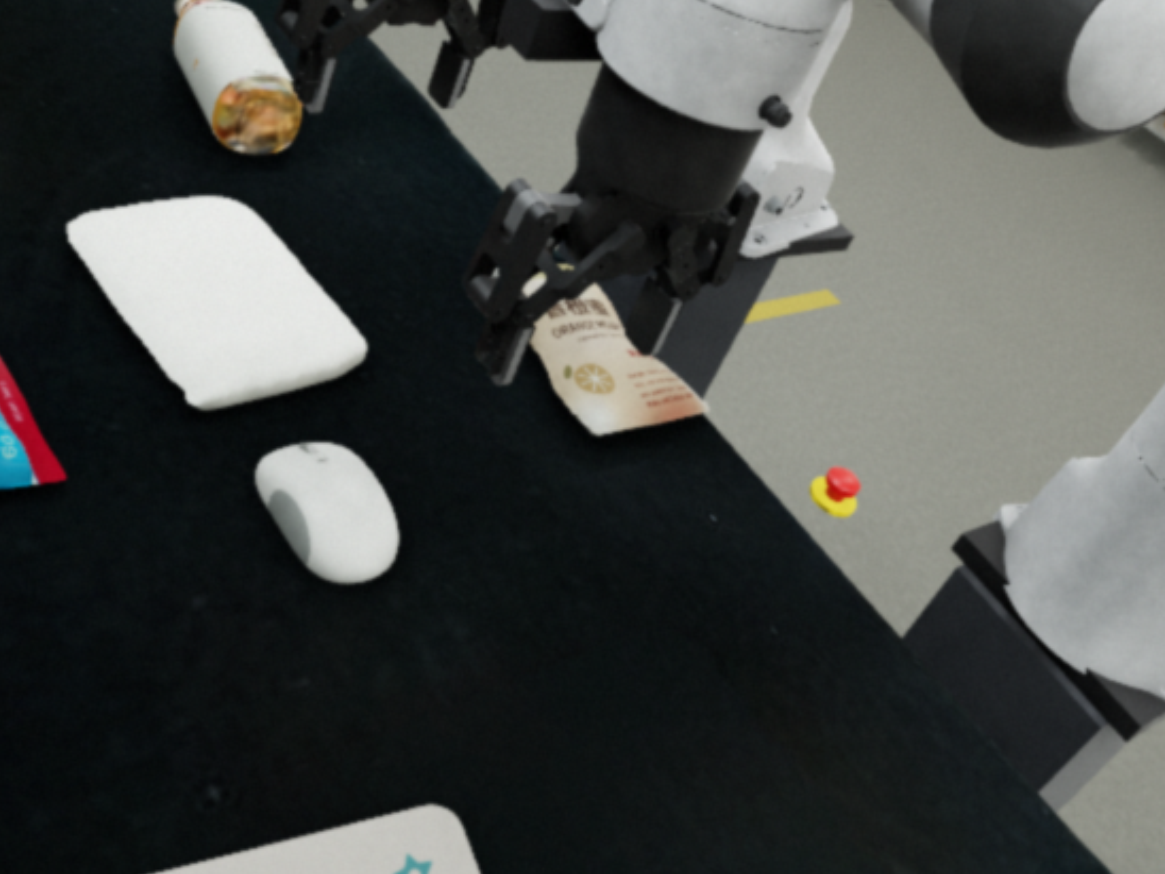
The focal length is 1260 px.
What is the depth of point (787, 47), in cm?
48.7
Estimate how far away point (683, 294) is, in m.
0.622
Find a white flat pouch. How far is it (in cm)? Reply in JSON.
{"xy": [186, 264], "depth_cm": 82.7}
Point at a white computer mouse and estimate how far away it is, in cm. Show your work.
Position in the image: (349, 498)
Edges: (286, 537), (377, 480)
Span in the image = sqrt((377 - 286)^2 + (537 - 480)^2) = 107 px
True span: about 5.9 cm
Depth = focal length * true span / span in the image = 1260 * 5.9 / 107 = 69.5 cm
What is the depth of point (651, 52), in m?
0.491
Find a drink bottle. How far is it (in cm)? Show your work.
Position in the image: (203, 45)
Edges: (195, 95), (276, 53)
Span in the image = sqrt((276 - 195)^2 + (95 - 53)^2) = 91 px
True span: about 7.0 cm
Depth = focal length * true span / span in the image = 1260 * 7.0 / 91 = 96.9 cm
